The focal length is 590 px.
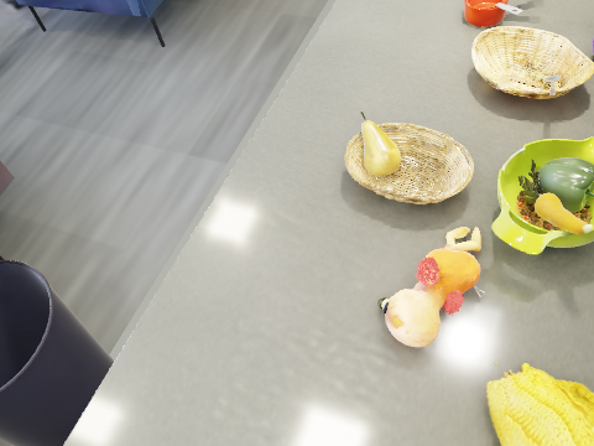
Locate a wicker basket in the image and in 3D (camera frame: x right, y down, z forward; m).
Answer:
[444,186], at (0.261, -0.064, 1.045)

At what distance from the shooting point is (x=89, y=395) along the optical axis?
1.466 metres

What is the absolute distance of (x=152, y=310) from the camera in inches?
39.31

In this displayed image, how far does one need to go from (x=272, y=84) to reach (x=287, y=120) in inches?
60.20

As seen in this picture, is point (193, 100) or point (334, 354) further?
point (193, 100)

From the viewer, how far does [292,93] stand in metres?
1.263

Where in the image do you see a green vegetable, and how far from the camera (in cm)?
(571,183), 90.9 cm

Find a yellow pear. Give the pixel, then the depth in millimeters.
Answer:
(386, 156), 1035 millimeters

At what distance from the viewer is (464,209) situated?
1018 mm

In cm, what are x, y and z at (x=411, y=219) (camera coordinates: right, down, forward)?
(19.8, -0.5, 102.3)

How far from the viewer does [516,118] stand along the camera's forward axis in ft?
3.676

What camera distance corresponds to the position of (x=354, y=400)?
0.854 meters

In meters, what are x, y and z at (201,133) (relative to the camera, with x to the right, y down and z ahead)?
(-0.419, -0.392, 2.573)

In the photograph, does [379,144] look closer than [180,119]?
Yes

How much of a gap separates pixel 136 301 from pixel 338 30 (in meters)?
1.239

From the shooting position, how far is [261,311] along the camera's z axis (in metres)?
0.964

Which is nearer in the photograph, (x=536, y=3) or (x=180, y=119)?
(x=536, y=3)

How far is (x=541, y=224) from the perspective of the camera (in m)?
0.954

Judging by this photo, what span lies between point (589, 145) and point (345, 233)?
416mm

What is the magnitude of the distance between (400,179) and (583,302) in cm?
36.1
